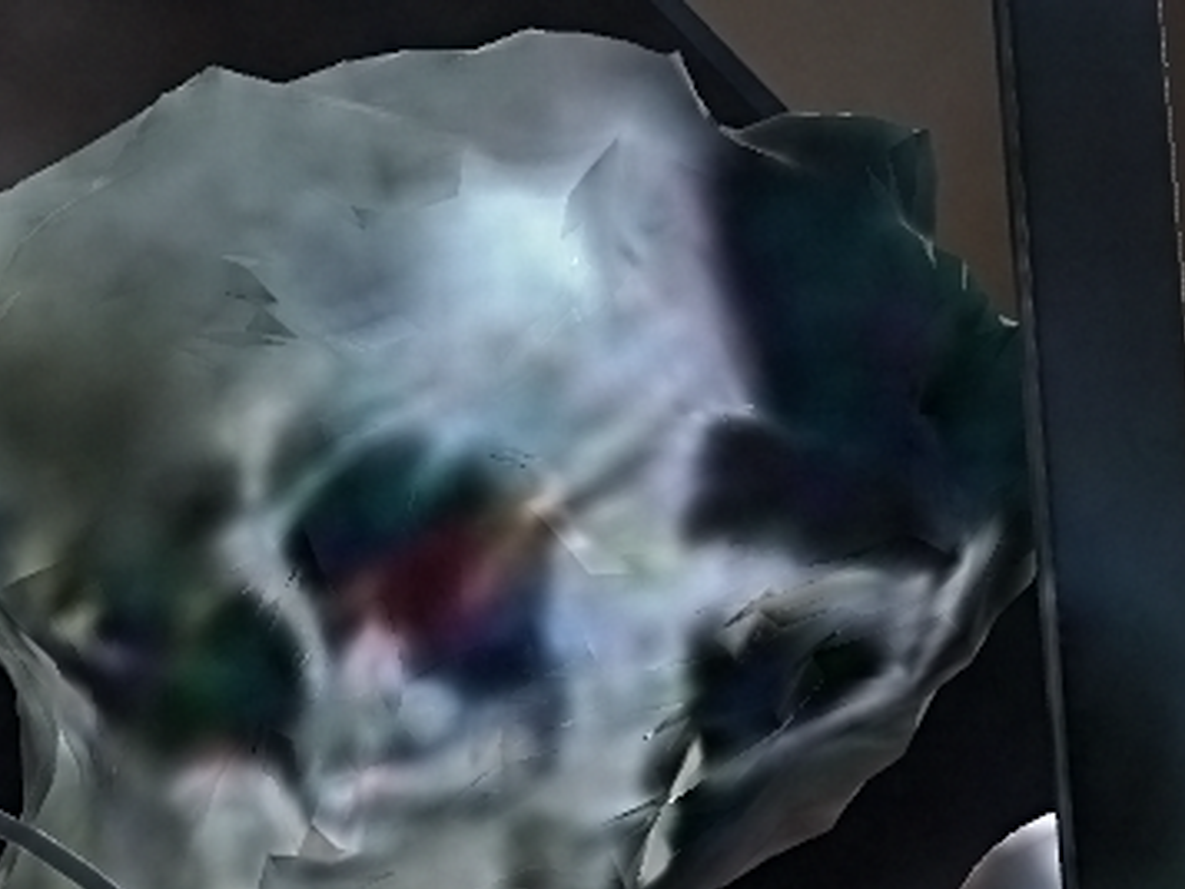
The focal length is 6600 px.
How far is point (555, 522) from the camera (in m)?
1.868
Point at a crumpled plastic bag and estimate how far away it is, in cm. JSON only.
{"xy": [648, 565], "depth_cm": 187.6}
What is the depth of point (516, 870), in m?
1.900
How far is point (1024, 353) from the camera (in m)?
0.915
